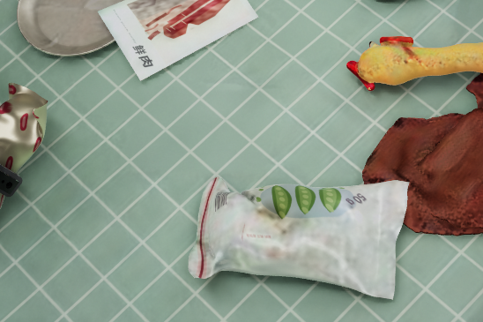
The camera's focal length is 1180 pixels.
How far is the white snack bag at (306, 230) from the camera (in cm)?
109.7
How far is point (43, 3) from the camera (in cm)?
128.0
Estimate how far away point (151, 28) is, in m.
1.231
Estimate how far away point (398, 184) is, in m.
1.091
